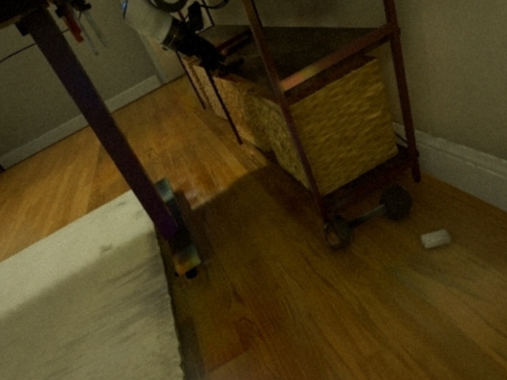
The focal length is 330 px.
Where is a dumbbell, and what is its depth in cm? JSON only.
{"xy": [339, 237], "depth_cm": 89.5}
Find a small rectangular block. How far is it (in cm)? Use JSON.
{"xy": [430, 238], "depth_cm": 80.8}
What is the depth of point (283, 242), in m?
1.04
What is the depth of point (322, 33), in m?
1.04
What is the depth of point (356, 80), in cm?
86.9
